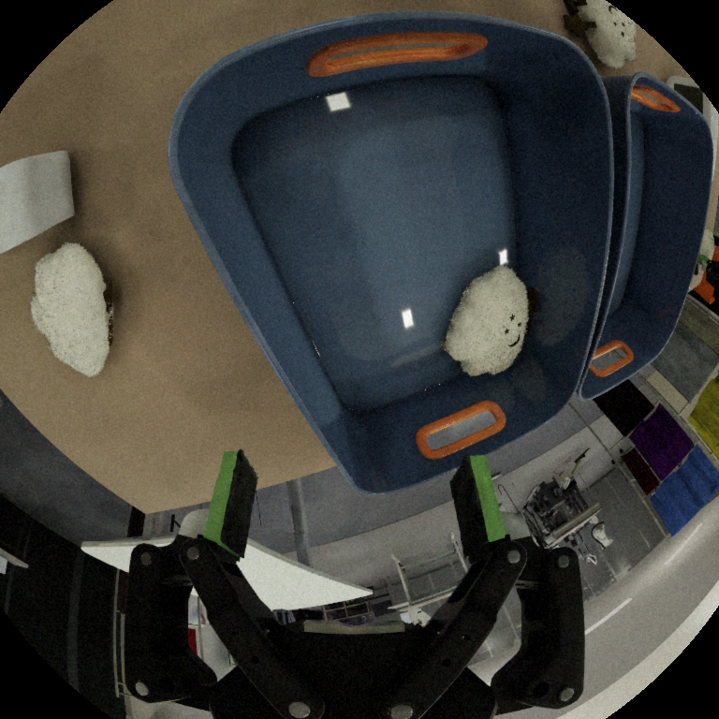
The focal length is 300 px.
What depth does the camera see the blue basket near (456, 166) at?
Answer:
~0.160 m.
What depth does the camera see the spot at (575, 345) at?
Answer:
~0.188 m.
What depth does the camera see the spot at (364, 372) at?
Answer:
~0.250 m.
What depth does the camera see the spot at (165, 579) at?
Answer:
~0.068 m.
